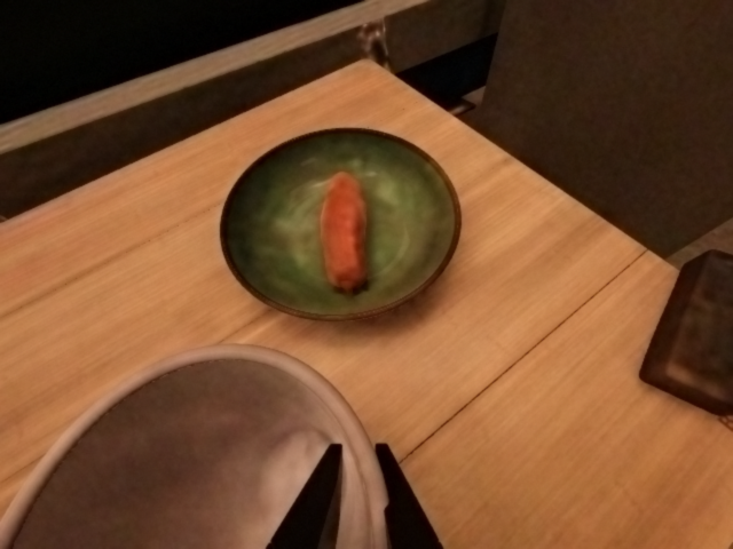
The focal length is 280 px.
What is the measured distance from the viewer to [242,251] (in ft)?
0.813

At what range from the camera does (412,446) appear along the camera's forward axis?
0.655 feet

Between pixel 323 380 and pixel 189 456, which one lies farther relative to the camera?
pixel 189 456

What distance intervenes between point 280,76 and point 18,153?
1.461 feet

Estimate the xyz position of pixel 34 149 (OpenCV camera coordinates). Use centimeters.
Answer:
(-53.3, -20.2, 45.8)

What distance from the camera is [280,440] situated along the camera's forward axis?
0.176 m

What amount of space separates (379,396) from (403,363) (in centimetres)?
3.1

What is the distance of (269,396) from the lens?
0.127 metres

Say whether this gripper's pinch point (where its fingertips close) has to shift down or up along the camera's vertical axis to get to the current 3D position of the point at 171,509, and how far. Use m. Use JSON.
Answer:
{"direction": "down", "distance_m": 0.034}

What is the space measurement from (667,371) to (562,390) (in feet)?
0.205

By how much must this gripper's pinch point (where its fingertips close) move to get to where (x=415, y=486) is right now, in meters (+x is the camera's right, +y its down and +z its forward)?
(0.036, 0.079, 0.091)

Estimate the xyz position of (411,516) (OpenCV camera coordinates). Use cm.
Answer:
(1.1, 5.8, 6.8)

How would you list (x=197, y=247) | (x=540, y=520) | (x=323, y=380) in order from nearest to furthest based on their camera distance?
(x=323, y=380), (x=540, y=520), (x=197, y=247)

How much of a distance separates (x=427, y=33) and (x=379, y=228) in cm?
65.2

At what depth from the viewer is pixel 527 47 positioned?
1.889 ft

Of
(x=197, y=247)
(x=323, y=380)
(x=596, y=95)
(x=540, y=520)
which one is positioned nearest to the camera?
(x=323, y=380)

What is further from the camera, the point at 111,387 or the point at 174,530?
the point at 111,387

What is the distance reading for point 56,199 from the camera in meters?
0.346

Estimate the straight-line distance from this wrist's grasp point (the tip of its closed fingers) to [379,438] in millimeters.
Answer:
120

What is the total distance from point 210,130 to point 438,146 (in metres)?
0.307

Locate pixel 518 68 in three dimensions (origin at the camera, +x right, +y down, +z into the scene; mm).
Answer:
(327, -445, 613)

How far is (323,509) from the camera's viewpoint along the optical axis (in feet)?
0.230

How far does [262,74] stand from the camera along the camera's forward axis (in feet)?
1.797

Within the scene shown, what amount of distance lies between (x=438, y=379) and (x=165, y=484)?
0.564 ft

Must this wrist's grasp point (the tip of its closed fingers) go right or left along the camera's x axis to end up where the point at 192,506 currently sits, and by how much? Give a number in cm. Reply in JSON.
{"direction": "left", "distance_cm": 7.3}

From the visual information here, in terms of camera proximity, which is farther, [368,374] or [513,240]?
[513,240]

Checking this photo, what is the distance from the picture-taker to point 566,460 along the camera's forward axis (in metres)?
0.190
